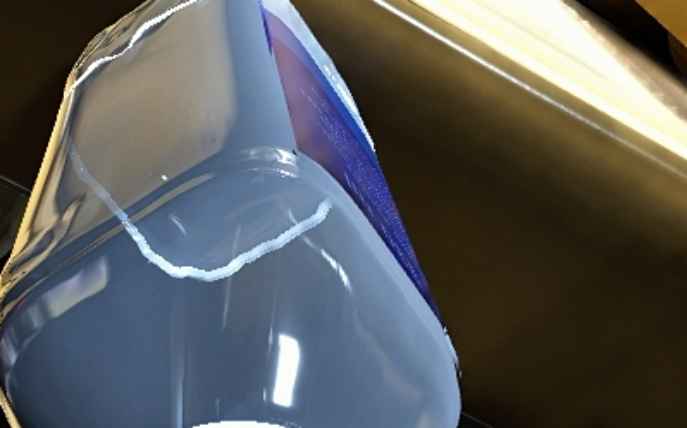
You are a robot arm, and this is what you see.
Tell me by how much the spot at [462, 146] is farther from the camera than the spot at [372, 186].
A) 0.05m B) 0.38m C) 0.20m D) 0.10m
D
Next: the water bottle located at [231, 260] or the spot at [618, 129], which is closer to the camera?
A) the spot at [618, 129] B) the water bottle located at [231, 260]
B
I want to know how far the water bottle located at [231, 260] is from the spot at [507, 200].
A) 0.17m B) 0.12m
A
